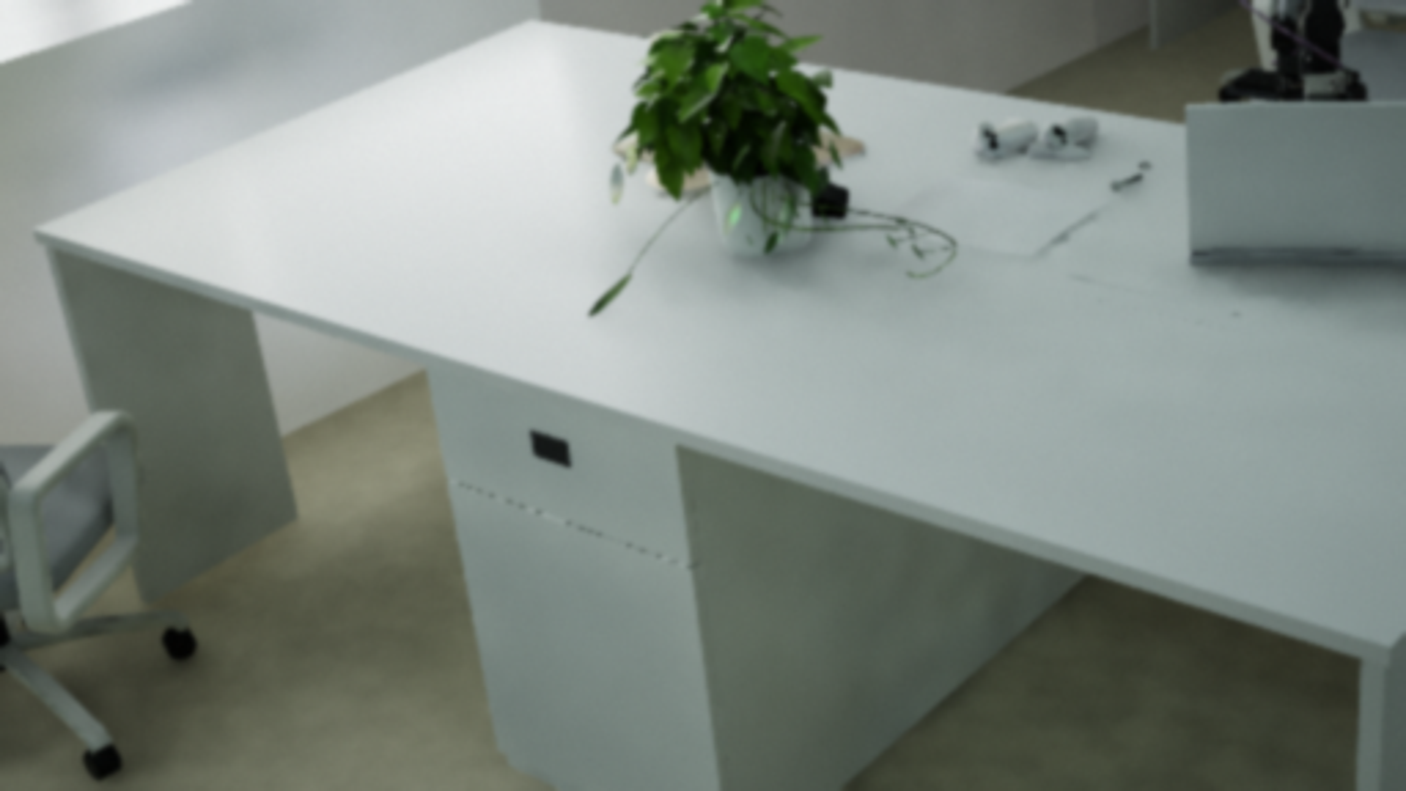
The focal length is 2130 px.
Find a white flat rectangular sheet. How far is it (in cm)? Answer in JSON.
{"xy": [1031, 223], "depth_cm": 314.7}
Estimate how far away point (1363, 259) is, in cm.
288.6
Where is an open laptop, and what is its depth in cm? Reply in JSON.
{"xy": [1300, 157], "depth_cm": 281.0}
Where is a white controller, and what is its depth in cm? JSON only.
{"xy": [1058, 146], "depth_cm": 335.2}
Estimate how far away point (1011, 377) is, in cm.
271.9
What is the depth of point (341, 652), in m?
3.707
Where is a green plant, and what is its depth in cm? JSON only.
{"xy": [726, 94], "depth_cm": 301.0}
